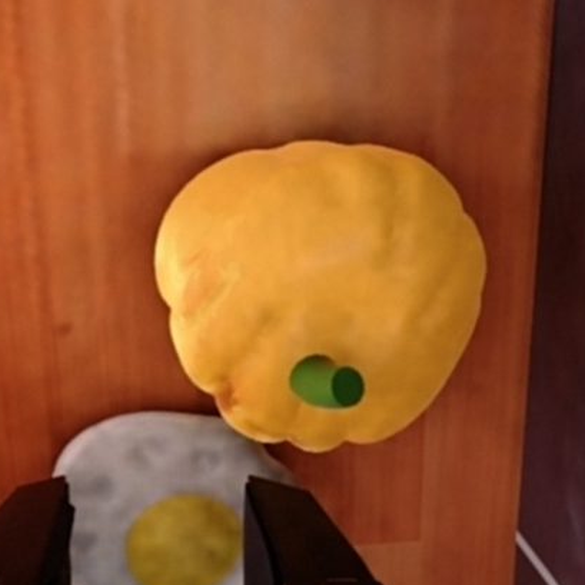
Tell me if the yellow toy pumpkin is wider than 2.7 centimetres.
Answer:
yes
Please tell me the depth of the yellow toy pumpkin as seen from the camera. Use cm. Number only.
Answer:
15.3
